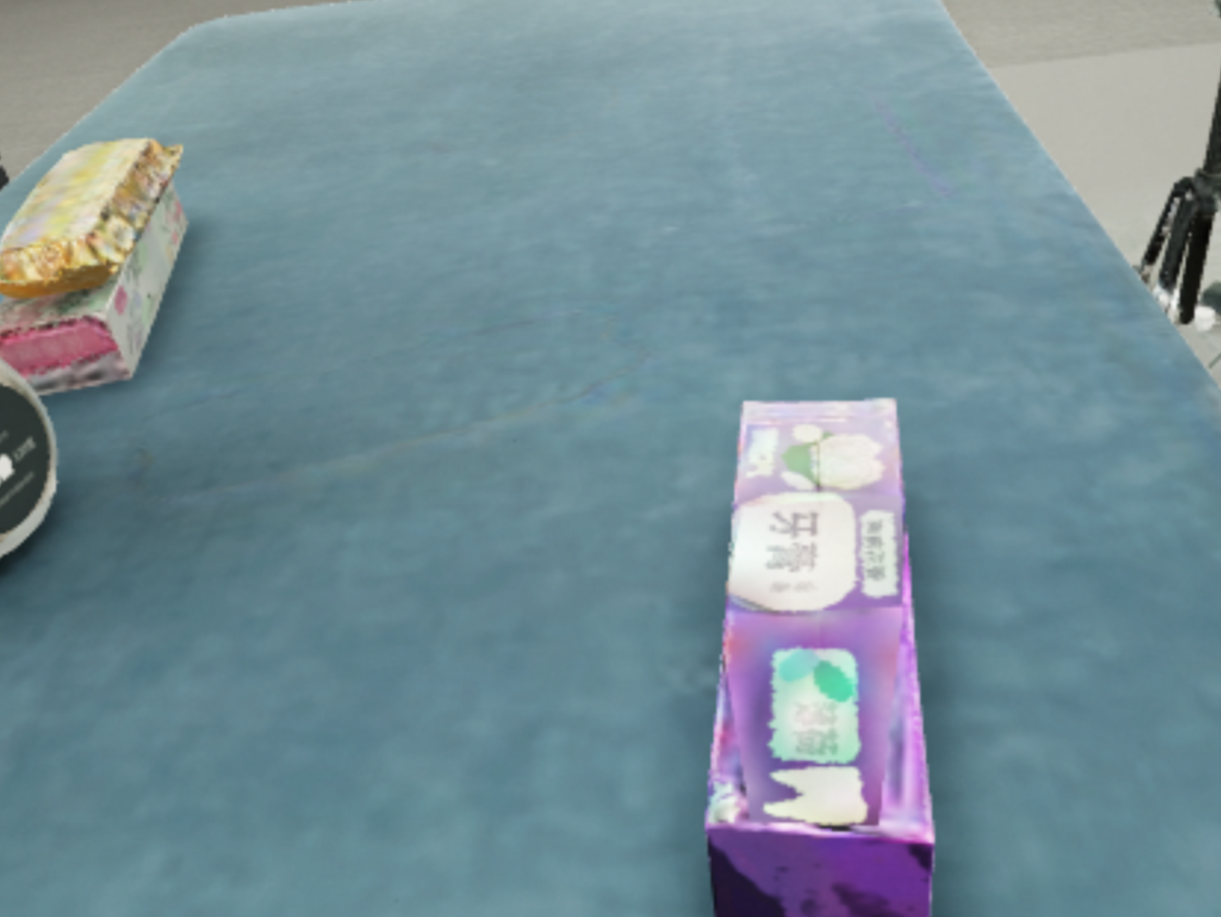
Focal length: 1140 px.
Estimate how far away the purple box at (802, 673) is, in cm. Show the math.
Actual size: about 5.2 cm
Edge pixels: (719, 673), (917, 673)
Apparent size = 917 - 719 = 198 px
Depth = focal length * actual size / apparent size = 1140 * 5.2 / 198 = 29.9 cm
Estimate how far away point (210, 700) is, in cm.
38.8
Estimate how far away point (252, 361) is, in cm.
57.6
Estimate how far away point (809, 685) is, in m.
0.302
